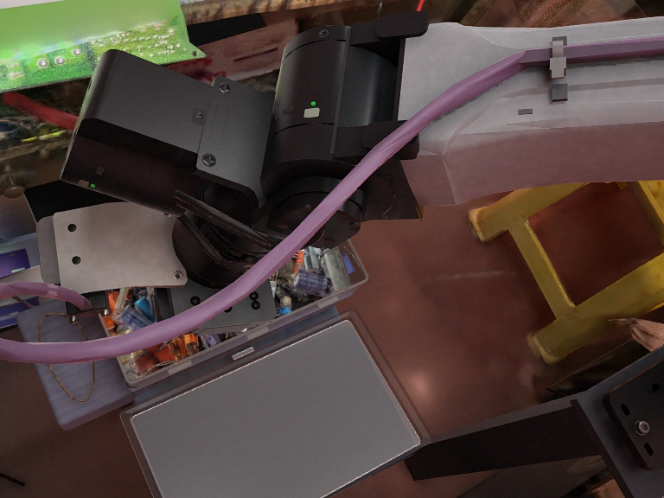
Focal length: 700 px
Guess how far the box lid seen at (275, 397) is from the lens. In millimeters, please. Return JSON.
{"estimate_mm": 543}

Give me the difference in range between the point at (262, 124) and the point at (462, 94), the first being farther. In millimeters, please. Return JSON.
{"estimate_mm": 72}

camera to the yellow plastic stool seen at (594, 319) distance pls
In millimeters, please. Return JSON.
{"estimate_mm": 1272}

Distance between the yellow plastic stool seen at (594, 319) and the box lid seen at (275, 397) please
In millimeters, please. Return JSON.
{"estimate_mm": 896}

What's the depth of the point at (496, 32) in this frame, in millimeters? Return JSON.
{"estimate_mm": 269}

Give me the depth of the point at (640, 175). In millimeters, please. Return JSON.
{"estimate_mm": 270}

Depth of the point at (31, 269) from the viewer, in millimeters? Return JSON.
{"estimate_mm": 961}

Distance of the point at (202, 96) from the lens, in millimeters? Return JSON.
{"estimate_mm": 315}

